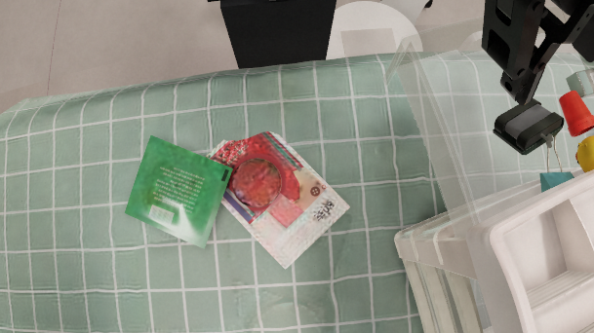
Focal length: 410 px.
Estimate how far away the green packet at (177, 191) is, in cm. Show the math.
Actual size ≈ 8.8 cm
Opposite edges: (162, 230), (193, 153)
Apparent size = √((193 - 162)² + (230 - 153)²) = 83 px
Distance = focal length × actual size / apparent size = 410 × 8.8 / 83 = 43.5 cm
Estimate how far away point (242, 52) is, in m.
0.574
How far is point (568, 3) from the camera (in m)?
0.143
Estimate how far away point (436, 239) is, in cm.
28.8
